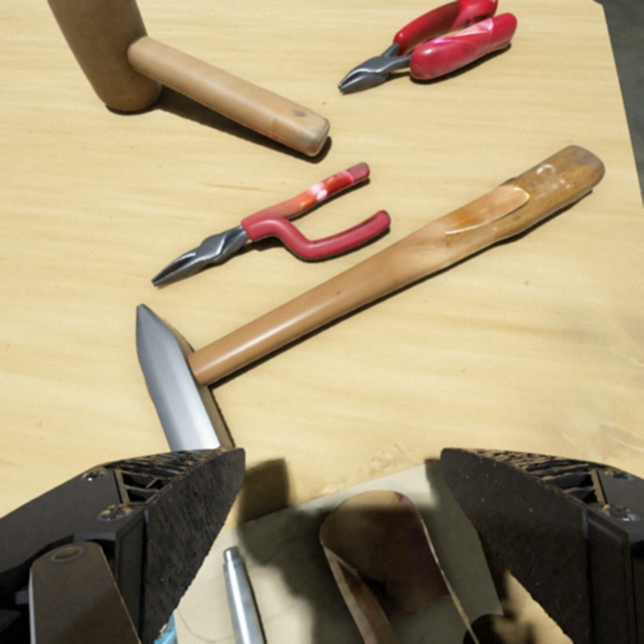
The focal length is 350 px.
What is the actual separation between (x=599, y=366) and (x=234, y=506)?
0.722 feet

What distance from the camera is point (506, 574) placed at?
16.6 cm

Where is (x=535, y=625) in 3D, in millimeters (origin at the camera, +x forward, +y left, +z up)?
(159, -98, -140)

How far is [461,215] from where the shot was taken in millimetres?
218

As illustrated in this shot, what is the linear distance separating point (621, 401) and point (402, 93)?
0.900ft

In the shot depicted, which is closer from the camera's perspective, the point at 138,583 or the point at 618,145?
the point at 138,583

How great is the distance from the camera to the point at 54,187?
27.4cm

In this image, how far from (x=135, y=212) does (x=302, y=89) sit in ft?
0.577

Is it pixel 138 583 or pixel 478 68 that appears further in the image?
pixel 478 68

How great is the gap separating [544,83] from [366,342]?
0.271 metres

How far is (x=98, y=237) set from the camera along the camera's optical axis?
0.254 meters

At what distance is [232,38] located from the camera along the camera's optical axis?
33.2cm

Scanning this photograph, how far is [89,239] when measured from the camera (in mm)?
254

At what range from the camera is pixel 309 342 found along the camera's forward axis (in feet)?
0.706

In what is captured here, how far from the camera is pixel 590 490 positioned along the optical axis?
7.3 centimetres

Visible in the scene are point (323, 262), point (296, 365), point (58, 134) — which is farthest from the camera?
point (58, 134)

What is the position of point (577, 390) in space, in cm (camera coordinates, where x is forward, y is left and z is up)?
(19.6, -14.4, -3.9)
